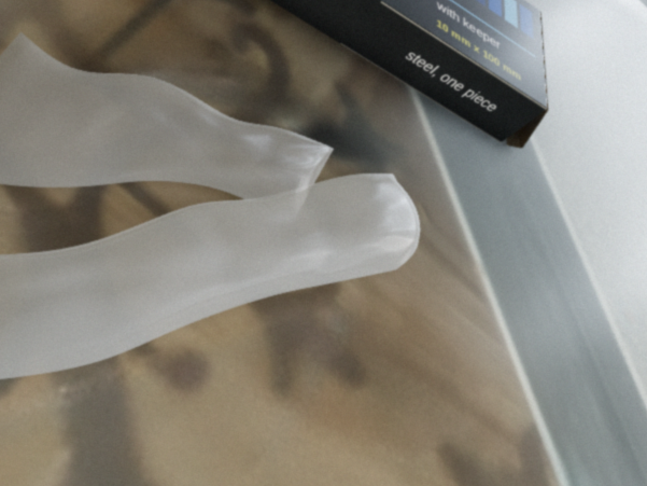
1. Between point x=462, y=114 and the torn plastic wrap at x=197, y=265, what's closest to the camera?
the torn plastic wrap at x=197, y=265
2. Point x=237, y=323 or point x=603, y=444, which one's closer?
point x=237, y=323
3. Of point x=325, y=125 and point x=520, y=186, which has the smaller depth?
point x=325, y=125
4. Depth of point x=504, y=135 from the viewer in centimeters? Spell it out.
twenty-nine centimetres
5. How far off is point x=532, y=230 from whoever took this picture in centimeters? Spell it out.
twenty-eight centimetres
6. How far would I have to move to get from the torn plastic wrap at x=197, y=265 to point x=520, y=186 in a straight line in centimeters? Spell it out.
fourteen centimetres
